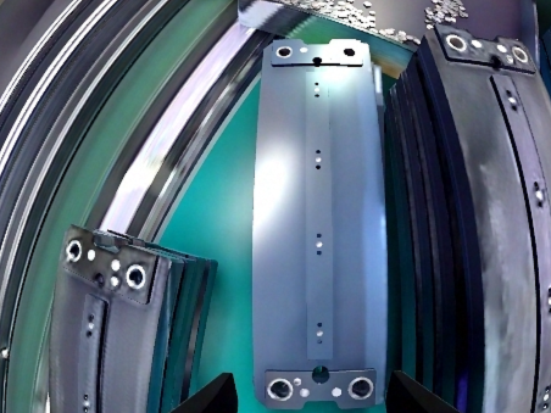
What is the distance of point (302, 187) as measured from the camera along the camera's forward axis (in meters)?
0.118

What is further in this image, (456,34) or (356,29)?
(356,29)

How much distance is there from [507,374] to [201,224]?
0.142 m

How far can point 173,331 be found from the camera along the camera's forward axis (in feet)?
0.328

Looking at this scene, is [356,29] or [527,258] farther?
[356,29]

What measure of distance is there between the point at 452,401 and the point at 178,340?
0.340 ft

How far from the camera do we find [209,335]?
0.436ft

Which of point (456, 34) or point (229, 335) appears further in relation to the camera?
point (229, 335)

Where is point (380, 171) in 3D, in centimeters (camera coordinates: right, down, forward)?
(4.3, -1.5, 11.5)

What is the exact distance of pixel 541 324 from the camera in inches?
2.27

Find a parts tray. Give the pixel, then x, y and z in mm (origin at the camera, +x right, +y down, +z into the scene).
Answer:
(485, 7), at (154, -157, 150)

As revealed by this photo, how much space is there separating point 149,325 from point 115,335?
16mm

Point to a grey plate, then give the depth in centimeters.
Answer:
(530, 161), 6.9 centimeters

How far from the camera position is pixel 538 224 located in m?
0.064

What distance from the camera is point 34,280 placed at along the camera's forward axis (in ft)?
0.510

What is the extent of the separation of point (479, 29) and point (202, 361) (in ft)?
0.877

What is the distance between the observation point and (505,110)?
7.3cm

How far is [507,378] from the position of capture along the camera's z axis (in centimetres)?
5.8

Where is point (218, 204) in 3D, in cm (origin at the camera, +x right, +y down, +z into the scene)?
(-2.8, -0.1, 14.6)
